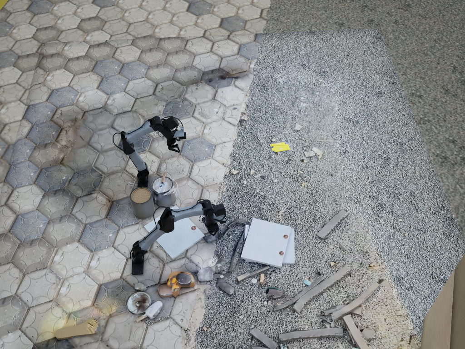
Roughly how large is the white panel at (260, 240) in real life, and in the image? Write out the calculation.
Real size ≈ 25.5 cm
Endpoints: (246, 237), (286, 247)
Apparent size = √((286 - 246)² + (247 - 237)²) = 41 px
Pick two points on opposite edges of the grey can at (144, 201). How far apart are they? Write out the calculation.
Real size ≈ 13.6 cm
Endpoints: (132, 205), (152, 200)
Apparent size = √((152 - 132)² + (205 - 200)²) = 21 px
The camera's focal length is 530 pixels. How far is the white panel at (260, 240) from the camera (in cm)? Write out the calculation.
Depth = focal length × real size / apparent size = 530 × 25.5 / 41 = 329.6 cm
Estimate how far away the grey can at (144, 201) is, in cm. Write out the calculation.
Depth = focal length × real size / apparent size = 530 × 13.6 / 21 = 343.2 cm
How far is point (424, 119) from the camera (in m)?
4.087
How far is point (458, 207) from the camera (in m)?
3.554
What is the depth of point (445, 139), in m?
3.950
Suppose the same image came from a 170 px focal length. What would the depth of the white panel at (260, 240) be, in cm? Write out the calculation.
Depth = focal length × real size / apparent size = 170 × 25.5 / 41 = 105.7 cm
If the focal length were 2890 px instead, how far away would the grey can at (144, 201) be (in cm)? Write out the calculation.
Depth = focal length × real size / apparent size = 2890 × 13.6 / 21 = 1871.6 cm
